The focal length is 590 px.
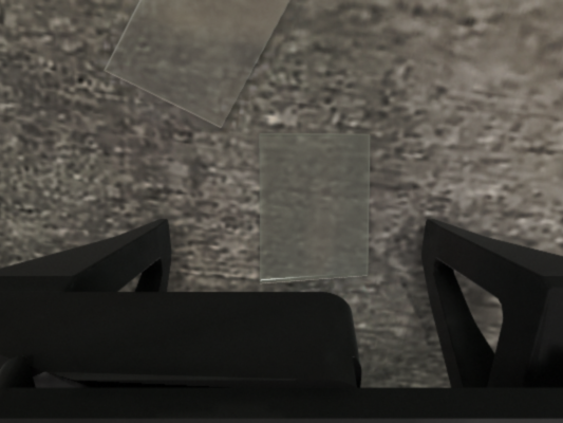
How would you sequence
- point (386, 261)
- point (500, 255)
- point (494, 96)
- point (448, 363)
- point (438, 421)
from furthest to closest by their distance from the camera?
point (386, 261), point (494, 96), point (448, 363), point (500, 255), point (438, 421)

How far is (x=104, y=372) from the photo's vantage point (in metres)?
0.093

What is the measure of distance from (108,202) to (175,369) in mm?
116

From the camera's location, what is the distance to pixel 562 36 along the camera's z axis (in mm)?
176

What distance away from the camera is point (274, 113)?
18.5cm

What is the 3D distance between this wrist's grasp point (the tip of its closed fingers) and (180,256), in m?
0.045

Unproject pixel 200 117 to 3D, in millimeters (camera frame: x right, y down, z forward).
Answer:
(-26, -30, 186)

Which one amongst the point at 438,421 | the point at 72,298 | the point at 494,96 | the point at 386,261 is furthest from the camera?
the point at 386,261

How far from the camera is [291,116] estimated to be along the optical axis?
0.609 ft

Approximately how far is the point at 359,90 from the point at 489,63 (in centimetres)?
4.0

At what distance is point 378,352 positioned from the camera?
0.721 ft

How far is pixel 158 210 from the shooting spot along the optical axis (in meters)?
0.198

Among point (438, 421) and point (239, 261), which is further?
point (239, 261)

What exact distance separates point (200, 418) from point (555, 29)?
0.156 meters

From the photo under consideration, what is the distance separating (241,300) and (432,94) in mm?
109

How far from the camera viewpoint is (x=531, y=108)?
18.4 cm

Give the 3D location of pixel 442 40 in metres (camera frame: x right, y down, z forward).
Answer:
(0.048, -0.051, 0.177)

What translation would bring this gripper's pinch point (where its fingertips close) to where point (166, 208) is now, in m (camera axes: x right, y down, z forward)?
(-0.044, -0.009, 0.011)

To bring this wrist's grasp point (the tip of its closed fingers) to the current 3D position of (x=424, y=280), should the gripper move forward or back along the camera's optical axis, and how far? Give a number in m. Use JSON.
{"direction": "forward", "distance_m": 0.021}

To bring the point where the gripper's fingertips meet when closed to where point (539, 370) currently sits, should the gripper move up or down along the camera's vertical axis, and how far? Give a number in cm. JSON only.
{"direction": "down", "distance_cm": 2.3}

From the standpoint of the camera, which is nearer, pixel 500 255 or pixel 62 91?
pixel 500 255

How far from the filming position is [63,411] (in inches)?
3.27

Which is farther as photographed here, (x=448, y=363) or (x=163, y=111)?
(x=163, y=111)

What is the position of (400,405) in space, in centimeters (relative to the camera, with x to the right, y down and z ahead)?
(1.7, 2.8, 8.4)

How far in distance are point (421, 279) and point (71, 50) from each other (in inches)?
5.44

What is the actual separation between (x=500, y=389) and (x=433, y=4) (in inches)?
4.85

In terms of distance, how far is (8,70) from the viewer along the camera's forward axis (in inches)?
7.10
